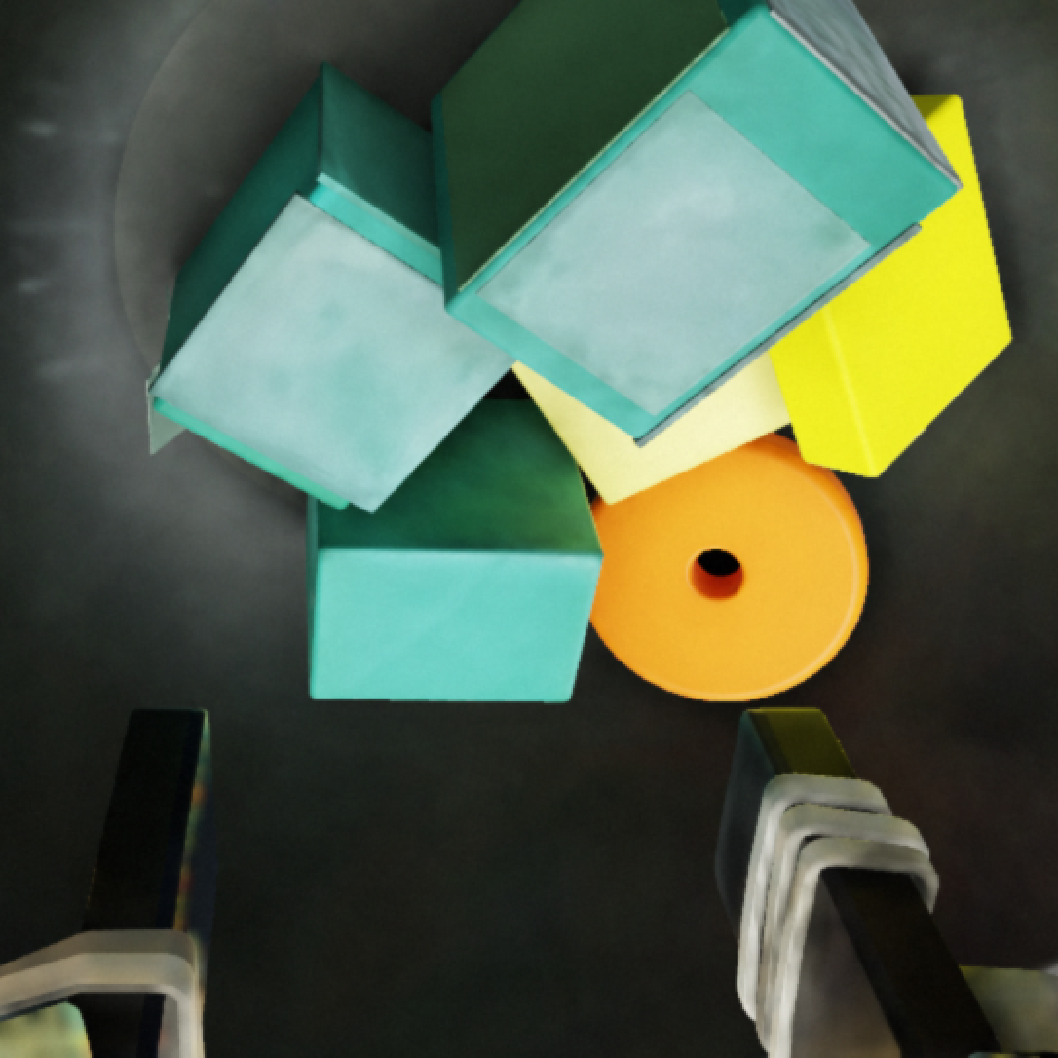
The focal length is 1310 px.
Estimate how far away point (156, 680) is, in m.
0.182
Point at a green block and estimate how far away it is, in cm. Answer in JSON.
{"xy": [642, 102], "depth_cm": 10.6}
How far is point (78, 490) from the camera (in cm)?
17.5
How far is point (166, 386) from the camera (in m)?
0.138
